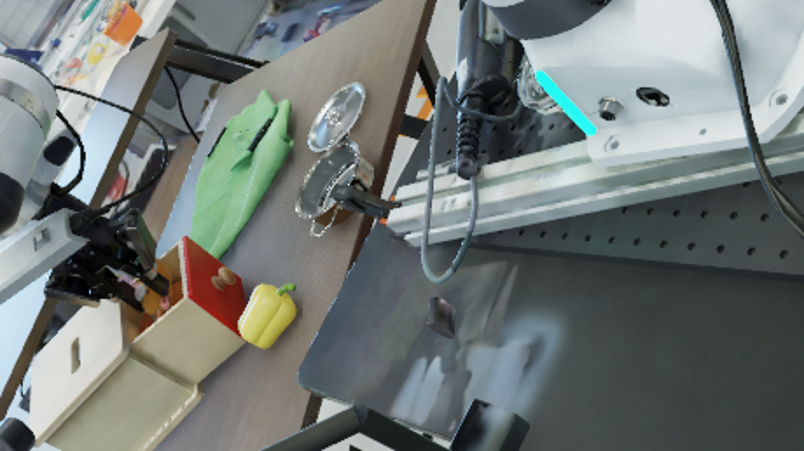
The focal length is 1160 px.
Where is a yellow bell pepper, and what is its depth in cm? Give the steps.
Position in the image: (263, 319)
Opposite edges: (253, 344), (283, 285)
Size in the image = √((283 - 253)² + (344 - 285)²) = 66 px
Actual size ≈ 6.7 cm
Distance from the camera = focal length · actual size / size in the image = 1160 · 6.7 / 66 = 117.8 cm
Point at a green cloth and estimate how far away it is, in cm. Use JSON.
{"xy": [222, 187], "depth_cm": 151.6}
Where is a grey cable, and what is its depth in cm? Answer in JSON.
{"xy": [427, 212], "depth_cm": 91.1}
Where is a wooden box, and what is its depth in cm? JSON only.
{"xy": [110, 392], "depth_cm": 121.7}
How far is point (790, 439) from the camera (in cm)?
66.5
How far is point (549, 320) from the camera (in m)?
0.867
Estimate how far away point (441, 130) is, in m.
1.109
